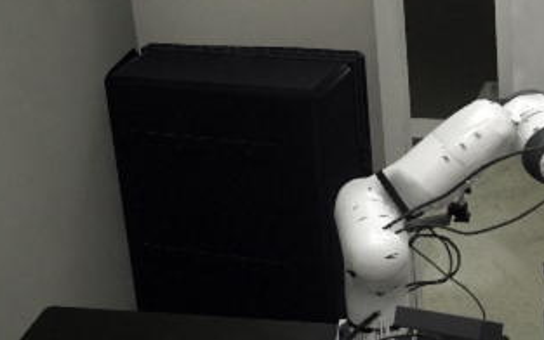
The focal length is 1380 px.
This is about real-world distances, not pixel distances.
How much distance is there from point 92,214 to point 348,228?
156.2 cm

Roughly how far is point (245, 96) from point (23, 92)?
567mm

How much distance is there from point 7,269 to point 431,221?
1.105 metres

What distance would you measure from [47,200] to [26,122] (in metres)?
0.230

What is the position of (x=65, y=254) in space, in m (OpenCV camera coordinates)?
(-0.542, 0.221, 3.602)

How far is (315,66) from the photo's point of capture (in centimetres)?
362.0

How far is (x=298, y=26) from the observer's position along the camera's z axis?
3754mm

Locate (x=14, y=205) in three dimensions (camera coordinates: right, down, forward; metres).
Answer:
(-0.627, 0.087, 3.347)

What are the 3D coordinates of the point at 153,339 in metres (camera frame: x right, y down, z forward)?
(-0.242, 0.348, 2.825)

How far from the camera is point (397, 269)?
7.426 ft

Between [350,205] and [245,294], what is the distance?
147.6cm

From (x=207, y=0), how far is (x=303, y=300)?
86.7cm

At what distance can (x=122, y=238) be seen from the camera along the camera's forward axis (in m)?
3.918

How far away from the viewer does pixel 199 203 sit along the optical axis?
3733 mm

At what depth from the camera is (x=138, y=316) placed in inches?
114.70

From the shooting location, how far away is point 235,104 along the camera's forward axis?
11.661ft

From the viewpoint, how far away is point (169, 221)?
149.67 inches

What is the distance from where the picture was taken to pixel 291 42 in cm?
378.1
